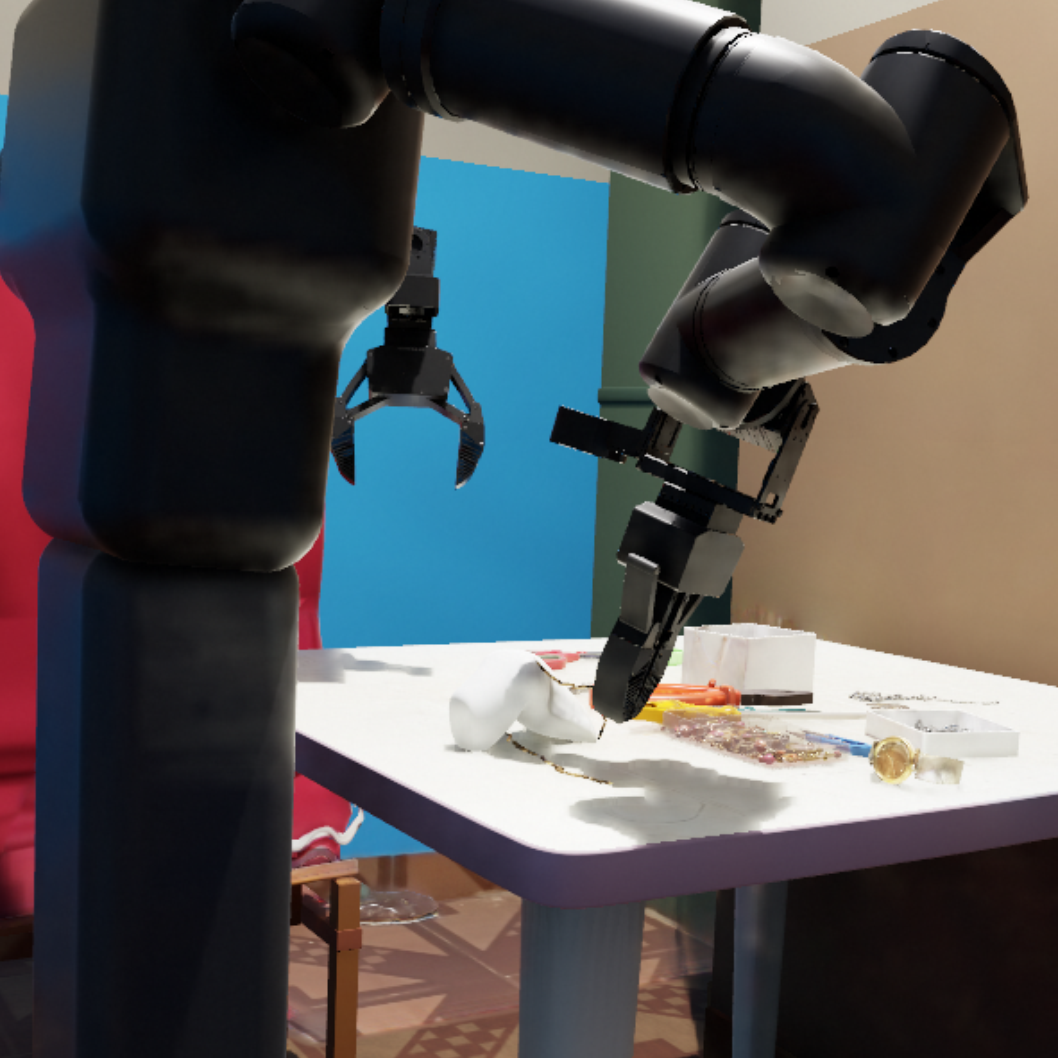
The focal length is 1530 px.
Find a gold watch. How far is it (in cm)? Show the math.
Pixel: (947, 770)
Endpoints: (868, 759), (959, 759)
Size in pixels = 959 - 868 = 91 px
True size ≈ 6.3 cm
Depth = focal length * true size / size in pixels = 1530 * 6.3 / 91 = 105.9 cm
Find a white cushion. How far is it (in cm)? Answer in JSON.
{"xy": [512, 688], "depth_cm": 113.6}
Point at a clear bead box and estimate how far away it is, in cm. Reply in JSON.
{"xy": [733, 722], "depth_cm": 121.1}
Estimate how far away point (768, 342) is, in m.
0.848
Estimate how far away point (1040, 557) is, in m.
1.615
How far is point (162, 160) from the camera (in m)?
0.830
